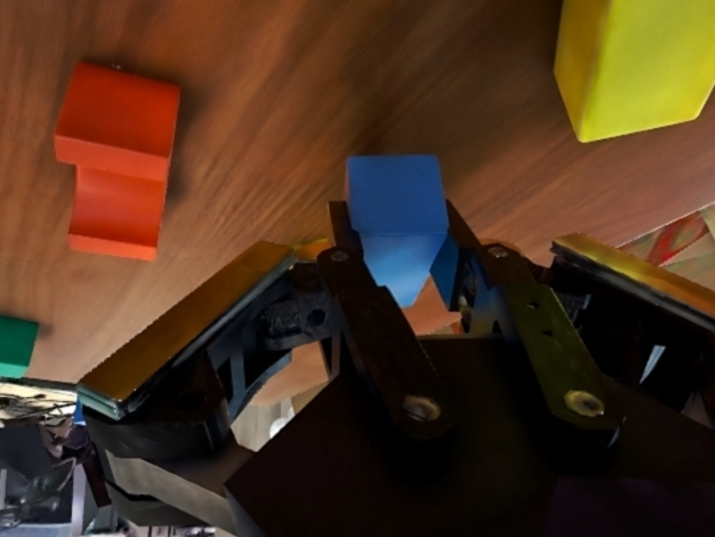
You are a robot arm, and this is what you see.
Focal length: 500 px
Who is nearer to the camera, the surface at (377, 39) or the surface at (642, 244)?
The surface at (377, 39).
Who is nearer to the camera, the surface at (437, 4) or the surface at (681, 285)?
The surface at (681, 285).
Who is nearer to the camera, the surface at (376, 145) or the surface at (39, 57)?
The surface at (39, 57).
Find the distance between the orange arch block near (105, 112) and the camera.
13.1 cm.
